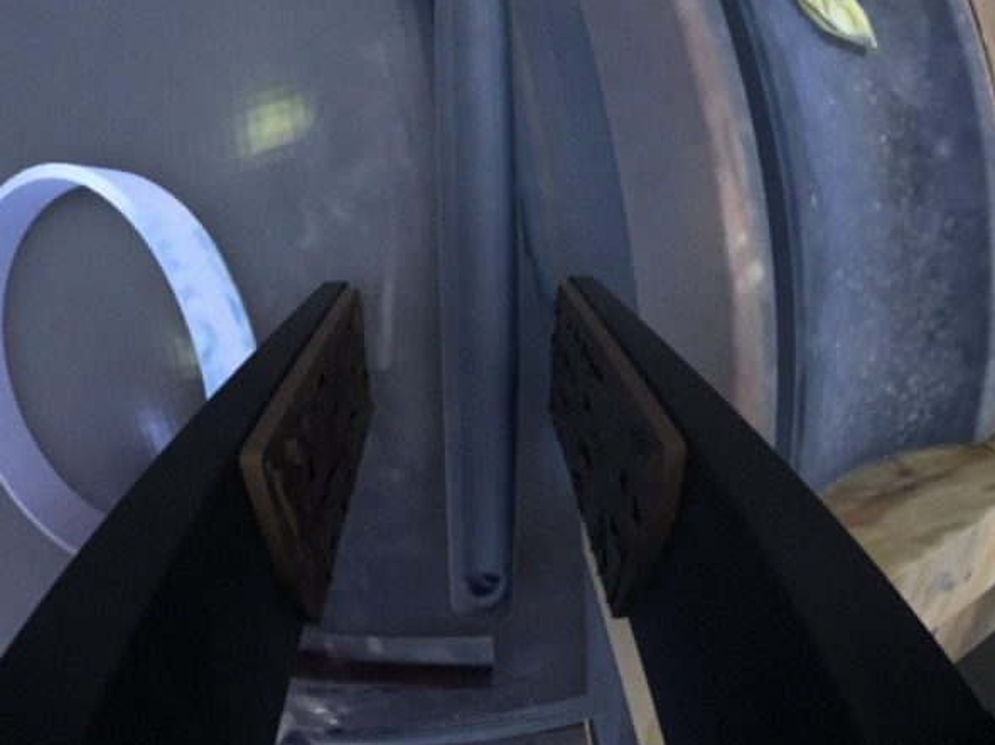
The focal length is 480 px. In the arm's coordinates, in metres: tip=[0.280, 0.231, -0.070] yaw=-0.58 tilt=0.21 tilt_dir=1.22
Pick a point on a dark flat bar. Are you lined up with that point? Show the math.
Dark flat bar: pixel (464, 46)
Spot straight below the gripper: (462, 339)
Gap right in the image ≈ 0.003 m
Gap up in the image ≈ 0.052 m
Image right, in the arm's axes = (cos(yaw), sin(yaw)) = (cos(-0.58), sin(-0.58)) = (0.836, -0.548)
Image up, in the arm's axes = (-sin(yaw), cos(yaw)) = (0.548, 0.836)
Move = gap right × image right + gap up × image up = 0.003 × (0.836, -0.548) + 0.052 × (0.548, 0.836) = (0.031, 0.042) m
Target = tip + move = (0.280, 0.231) + (0.031, 0.042) = (0.311, 0.273) m
Length of the move = √(0.031² + 0.042²) = 0.052 m
Lined up (within 0.02 m)? 0.052 ≥ 0.02, so no
